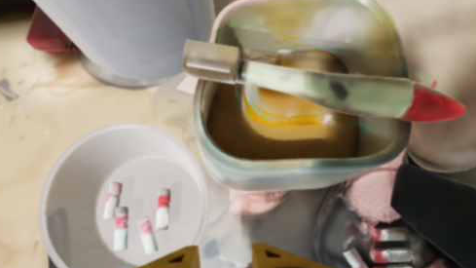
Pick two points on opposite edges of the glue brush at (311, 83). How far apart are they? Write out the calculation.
Real size ≈ 13.2 cm
Endpoints: (183, 60), (465, 112)
Size in pixels = √((465 − 183)² + (112 − 60)²) = 287 px
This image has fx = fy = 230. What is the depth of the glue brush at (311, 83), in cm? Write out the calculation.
Depth = focal length × real size ÷ size in pixels = 230 × 13.2 ÷ 287 = 10.6 cm
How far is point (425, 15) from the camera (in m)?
0.156
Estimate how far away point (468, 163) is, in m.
0.149
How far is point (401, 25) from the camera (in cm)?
16.9
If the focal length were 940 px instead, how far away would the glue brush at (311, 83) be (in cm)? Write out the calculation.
Depth = focal length × real size ÷ size in pixels = 940 × 13.2 ÷ 287 = 43.2 cm
